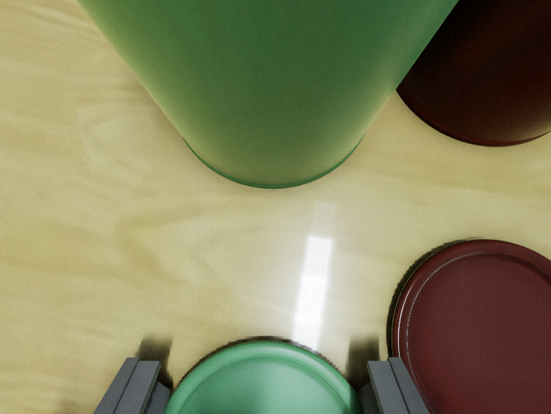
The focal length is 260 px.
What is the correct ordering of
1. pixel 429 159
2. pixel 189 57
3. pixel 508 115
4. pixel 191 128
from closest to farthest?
pixel 189 57 < pixel 191 128 < pixel 508 115 < pixel 429 159

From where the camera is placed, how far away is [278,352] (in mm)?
107

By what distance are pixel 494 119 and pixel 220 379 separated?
15.7cm

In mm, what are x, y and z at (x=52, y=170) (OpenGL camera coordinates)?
(-108, 17, -128)

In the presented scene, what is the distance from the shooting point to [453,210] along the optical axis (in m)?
0.123

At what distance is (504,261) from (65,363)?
0.194 m

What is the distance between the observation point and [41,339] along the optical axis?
11.4cm

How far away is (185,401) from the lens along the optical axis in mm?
105

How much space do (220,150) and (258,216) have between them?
42mm

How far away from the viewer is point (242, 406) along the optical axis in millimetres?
106

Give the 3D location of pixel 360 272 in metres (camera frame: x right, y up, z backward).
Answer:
(0.038, -0.029, -0.119)

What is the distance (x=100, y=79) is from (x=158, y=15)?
12.8cm

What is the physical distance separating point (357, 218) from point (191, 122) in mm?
83

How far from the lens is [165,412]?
103 millimetres

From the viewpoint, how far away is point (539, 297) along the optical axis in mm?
113

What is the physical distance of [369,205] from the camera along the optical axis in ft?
0.407

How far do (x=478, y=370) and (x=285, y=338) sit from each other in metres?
0.080

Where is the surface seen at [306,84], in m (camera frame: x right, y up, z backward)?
(0.006, 0.024, -0.052)

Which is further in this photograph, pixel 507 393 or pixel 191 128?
pixel 507 393

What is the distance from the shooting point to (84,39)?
14.2 cm

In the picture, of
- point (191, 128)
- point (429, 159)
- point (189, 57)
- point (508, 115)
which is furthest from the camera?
point (429, 159)

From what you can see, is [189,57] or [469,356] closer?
[189,57]
